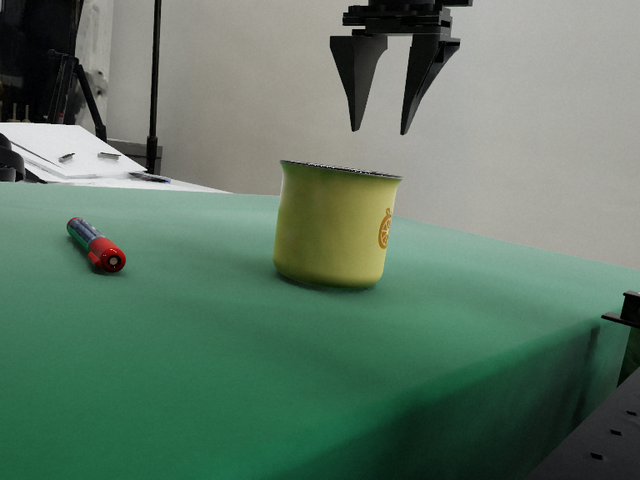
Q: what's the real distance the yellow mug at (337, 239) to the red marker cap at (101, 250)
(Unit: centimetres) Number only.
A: 15.8
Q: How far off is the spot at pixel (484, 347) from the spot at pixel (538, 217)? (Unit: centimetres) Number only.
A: 134.6
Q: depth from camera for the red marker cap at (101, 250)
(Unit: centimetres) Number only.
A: 34.2
